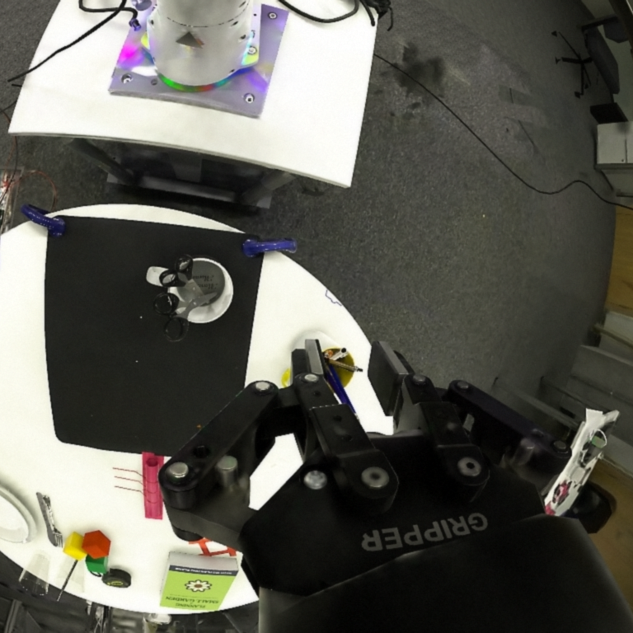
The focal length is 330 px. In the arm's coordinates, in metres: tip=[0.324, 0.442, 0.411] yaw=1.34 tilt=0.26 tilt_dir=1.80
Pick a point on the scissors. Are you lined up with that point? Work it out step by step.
Scissors: at (194, 303)
Going straight down, the gripper lands at: (243, 272)
Error right in the image ≈ -0.081 m
Error up in the image ≈ -0.036 m
Image right, in the arm's axes = (cos(yaw), sin(yaw)) = (cos(1.34), sin(1.34)) = (0.229, 0.973)
Image up, in the arm's axes = (-sin(yaw), cos(yaw)) = (-0.973, 0.229)
Move = error right * image right + error up * image up = -0.081 * (0.229, 0.973) + (-0.036) * (-0.973, 0.229) = (0.016, -0.087) m
Target = tip + move = (0.324, 0.442) + (0.016, -0.087) = (0.340, 0.355) m
Length of the move = sqrt(0.016^2 + (-0.087)^2) = 0.088 m
Lined up (within 0.02 m)? 0.088 >= 0.02, so no
